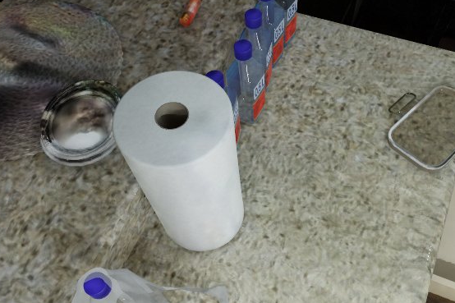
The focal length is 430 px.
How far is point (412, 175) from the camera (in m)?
0.784
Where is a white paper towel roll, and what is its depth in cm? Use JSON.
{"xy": [186, 192], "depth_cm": 54.6}
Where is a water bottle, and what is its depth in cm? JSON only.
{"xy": [250, 104], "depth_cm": 79.6}
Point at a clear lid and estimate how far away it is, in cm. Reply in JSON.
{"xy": [441, 103], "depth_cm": 83.9}
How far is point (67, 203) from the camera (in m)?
0.667
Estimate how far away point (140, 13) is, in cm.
85.5
